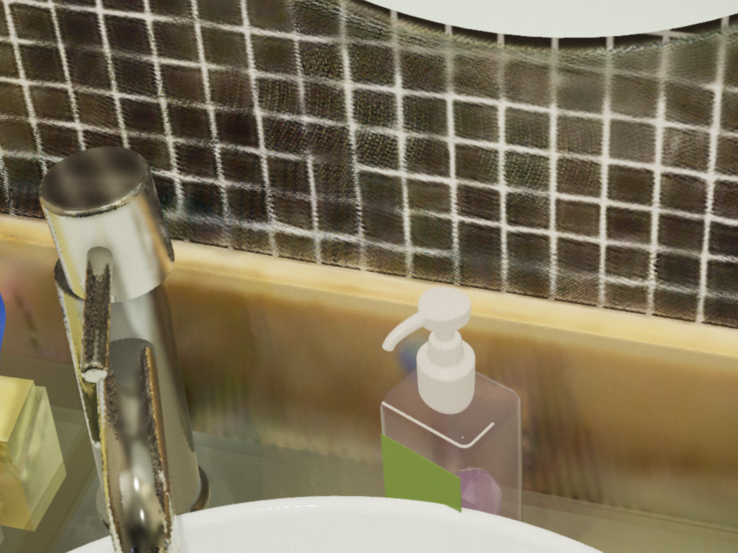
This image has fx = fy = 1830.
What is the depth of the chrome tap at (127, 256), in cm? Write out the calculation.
True span ~ 4.6 cm
Edges: (63, 272), (172, 246)
Span in pixels = sqrt((172 - 63)**2 + (272 - 246)**2) = 112 px
Depth = focal length * true span / span in pixels = 1830 * 4.6 / 112 = 75.2 cm
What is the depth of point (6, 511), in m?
0.85
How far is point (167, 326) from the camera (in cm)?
79.2
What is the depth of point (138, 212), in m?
0.73
